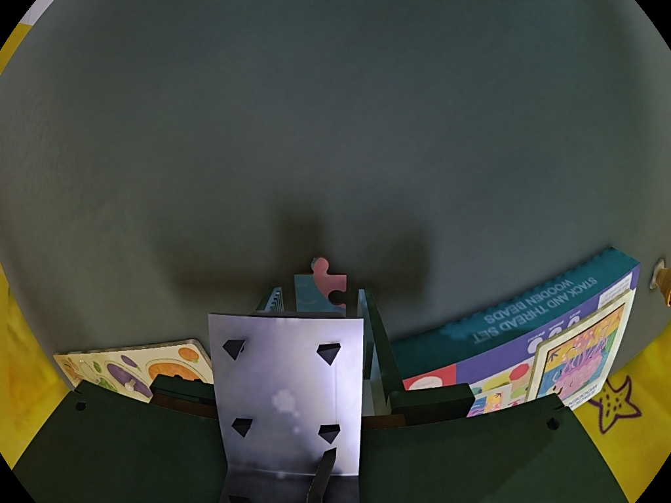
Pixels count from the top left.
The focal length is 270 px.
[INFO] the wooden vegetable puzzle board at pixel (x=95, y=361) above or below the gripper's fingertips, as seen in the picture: Below
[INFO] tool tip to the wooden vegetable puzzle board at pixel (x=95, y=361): 0.265 m
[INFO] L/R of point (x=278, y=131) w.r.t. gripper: Left
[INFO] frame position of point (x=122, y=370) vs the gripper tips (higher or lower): Lower
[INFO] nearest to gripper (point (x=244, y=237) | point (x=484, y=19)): Point (x=244, y=237)
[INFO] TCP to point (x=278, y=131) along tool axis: 0.013 m
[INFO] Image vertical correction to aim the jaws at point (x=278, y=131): Up
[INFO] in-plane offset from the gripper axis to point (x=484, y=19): Right 0.097 m / up 0.175 m
